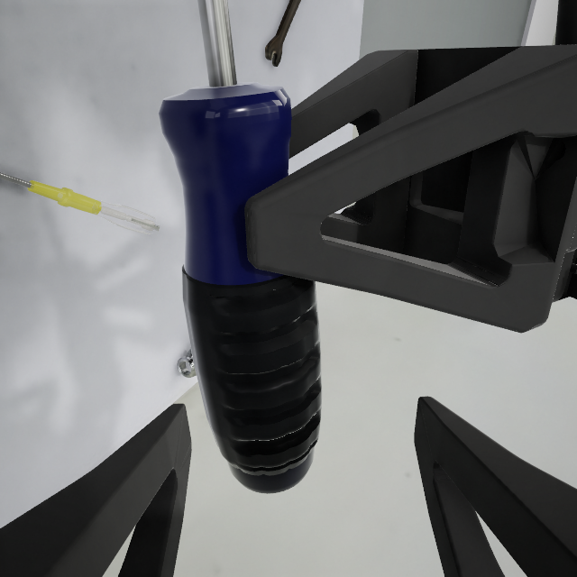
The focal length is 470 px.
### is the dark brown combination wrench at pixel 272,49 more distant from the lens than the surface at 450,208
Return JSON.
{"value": true}

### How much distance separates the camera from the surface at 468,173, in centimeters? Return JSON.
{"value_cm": 16.3}

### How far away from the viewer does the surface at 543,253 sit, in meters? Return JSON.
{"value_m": 0.114}

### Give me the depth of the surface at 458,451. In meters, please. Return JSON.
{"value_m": 0.084}

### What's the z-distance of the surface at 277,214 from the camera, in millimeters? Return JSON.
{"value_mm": 95}

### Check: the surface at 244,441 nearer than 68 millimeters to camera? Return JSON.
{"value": false}

